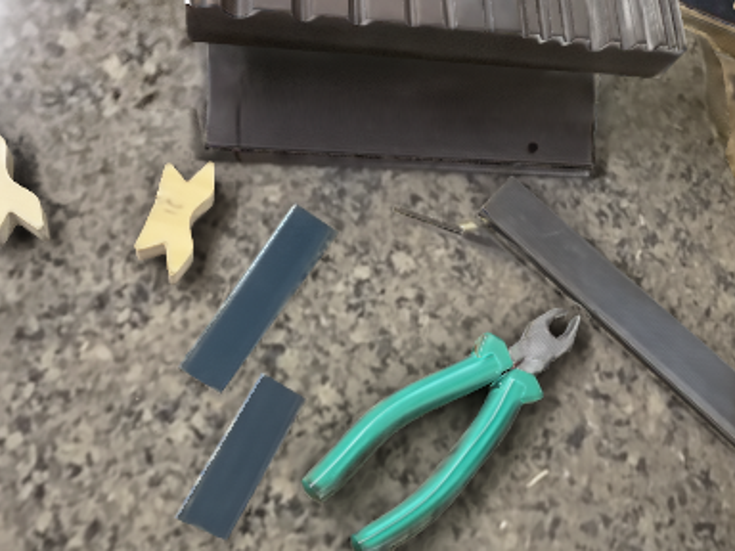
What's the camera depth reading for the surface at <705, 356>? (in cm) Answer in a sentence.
Measured from the camera, the surface at <705, 356> is 43.2cm away.

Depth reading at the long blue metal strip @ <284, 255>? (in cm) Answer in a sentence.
The long blue metal strip @ <284, 255> has a depth from the camera of 41.4cm.

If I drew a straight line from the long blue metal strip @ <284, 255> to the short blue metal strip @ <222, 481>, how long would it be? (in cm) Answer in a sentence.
The short blue metal strip @ <222, 481> lies at a distance from the long blue metal strip @ <284, 255> of about 11.2cm.

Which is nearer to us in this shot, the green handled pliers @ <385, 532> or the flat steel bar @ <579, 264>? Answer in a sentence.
Between the green handled pliers @ <385, 532> and the flat steel bar @ <579, 264>, the one that comes first in depth is the green handled pliers.

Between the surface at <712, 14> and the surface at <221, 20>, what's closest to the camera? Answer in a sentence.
Of the surface at <712, 14> and the surface at <221, 20>, the shallower in depth is the surface at <221, 20>.

